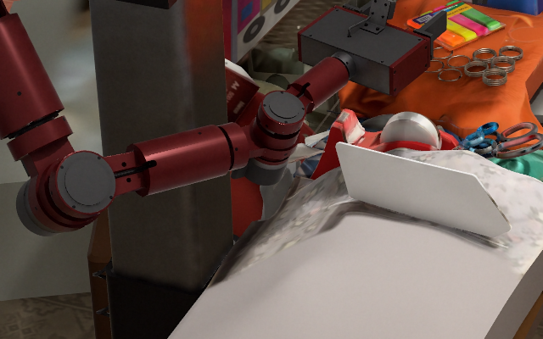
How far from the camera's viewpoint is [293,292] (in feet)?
7.967

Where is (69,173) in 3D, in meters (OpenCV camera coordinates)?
(-0.235, 0.004, 2.317)

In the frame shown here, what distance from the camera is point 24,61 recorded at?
92.50 inches

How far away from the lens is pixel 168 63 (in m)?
2.757

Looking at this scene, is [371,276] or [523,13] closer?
[371,276]

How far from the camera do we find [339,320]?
2387 millimetres

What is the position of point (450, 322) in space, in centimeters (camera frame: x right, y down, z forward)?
(21.2, 18.1, 235.4)

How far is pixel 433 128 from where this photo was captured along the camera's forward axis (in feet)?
8.811

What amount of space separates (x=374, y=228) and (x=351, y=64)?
21.0cm

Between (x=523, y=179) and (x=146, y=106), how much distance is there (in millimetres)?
567

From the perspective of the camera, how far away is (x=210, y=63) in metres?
2.839

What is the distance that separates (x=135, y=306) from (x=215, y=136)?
689 millimetres

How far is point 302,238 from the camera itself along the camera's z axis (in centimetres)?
255.0

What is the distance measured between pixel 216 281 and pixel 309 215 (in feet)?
0.511

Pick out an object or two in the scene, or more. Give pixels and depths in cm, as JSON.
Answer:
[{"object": "flat white panel", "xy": [367, 170], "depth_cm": 253.9}, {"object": "blue scissors", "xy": [468, 140], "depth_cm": 266.0}]

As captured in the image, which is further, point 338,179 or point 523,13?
point 523,13

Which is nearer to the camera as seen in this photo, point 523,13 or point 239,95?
point 523,13

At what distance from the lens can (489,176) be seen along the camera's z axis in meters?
2.572
